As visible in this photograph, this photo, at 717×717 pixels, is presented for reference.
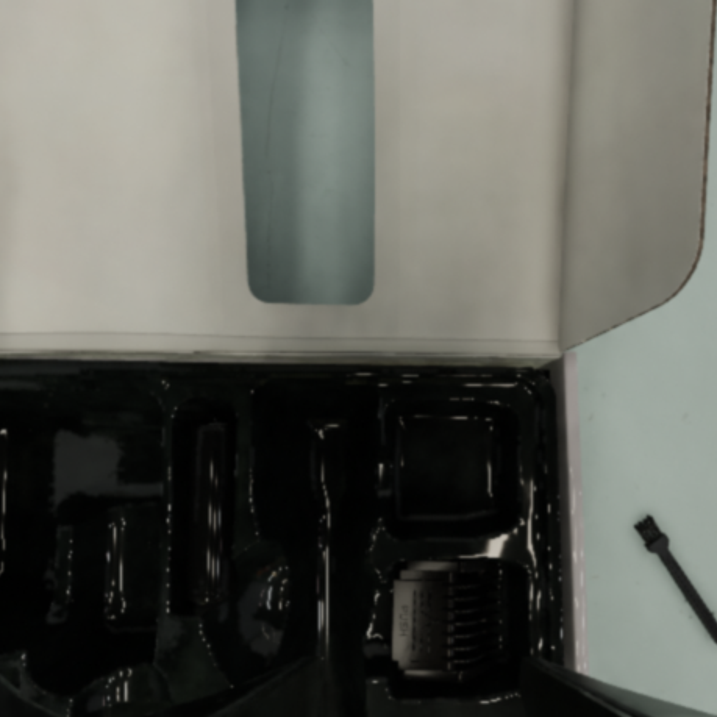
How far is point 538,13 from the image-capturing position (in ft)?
0.473

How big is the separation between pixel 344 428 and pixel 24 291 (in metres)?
0.124

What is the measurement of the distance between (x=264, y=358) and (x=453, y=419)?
0.081 m

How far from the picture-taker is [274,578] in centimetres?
15.5

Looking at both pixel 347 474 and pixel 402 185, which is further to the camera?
pixel 347 474

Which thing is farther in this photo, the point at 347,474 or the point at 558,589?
the point at 347,474

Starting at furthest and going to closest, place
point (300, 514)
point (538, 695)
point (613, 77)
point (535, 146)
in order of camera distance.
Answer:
point (300, 514)
point (535, 146)
point (613, 77)
point (538, 695)

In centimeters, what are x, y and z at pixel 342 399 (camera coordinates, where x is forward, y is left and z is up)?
(16.9, 0.5, -2.1)

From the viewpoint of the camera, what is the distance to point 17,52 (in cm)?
15.5

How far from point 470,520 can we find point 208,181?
16.0 cm

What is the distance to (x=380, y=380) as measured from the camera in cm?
14.7

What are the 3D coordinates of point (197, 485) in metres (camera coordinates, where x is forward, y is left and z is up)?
(0.147, 0.060, -0.051)

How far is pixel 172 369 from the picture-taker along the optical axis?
0.150 metres

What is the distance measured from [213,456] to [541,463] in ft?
0.417

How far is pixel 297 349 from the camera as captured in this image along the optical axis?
0.143 m

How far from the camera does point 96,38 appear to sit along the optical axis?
15.3 centimetres

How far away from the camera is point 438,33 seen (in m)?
0.147
